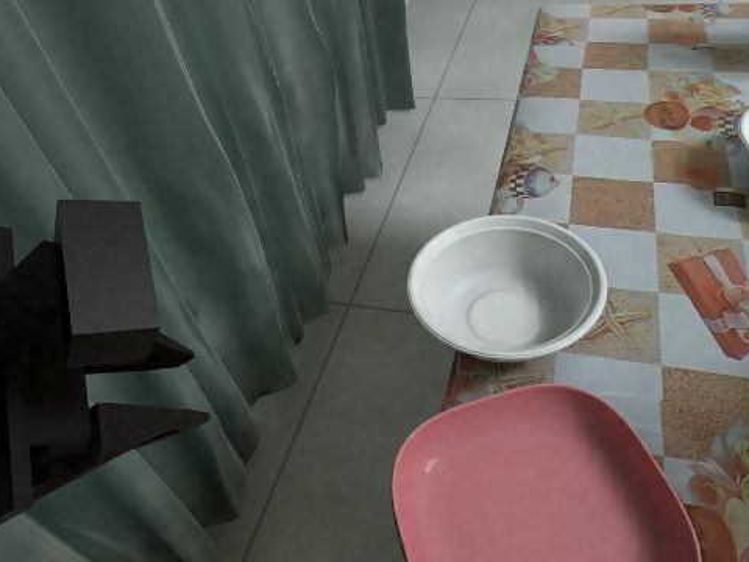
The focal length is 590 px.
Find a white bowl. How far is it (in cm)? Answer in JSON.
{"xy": [559, 295], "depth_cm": 44.9}
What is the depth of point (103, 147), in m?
0.664
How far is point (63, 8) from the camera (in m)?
0.570
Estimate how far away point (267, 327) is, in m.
0.944
